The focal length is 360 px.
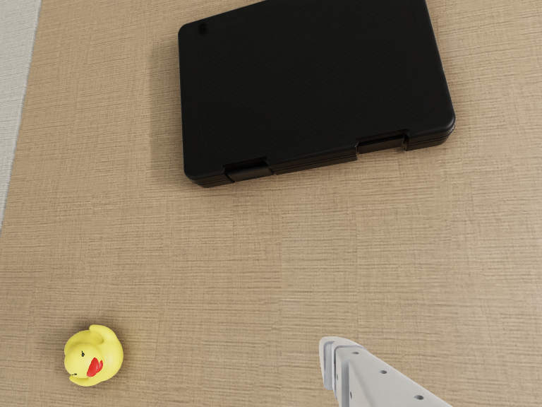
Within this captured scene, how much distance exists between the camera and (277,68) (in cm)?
21.1

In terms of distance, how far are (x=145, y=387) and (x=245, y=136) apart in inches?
6.16

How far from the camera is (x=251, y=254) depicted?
0.211 meters

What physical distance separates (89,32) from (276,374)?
0.286m

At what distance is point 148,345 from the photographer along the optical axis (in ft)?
0.704

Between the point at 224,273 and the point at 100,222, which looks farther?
the point at 100,222

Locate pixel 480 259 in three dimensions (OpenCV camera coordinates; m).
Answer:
(0.105, 0.028, 0.180)

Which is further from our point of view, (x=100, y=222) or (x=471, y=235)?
(x=100, y=222)

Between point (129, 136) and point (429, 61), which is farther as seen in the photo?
point (129, 136)

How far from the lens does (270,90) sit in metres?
0.209

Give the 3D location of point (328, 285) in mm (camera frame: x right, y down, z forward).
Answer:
(31, 44, 196)

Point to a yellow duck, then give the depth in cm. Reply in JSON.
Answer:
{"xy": [91, 364], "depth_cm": 19.6}

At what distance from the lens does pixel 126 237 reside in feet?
0.771

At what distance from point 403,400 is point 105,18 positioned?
0.325 meters

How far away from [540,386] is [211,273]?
0.171m

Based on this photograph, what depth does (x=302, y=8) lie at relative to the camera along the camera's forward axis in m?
0.216

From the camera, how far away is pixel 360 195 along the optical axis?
7.98 inches

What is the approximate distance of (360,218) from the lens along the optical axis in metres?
0.200
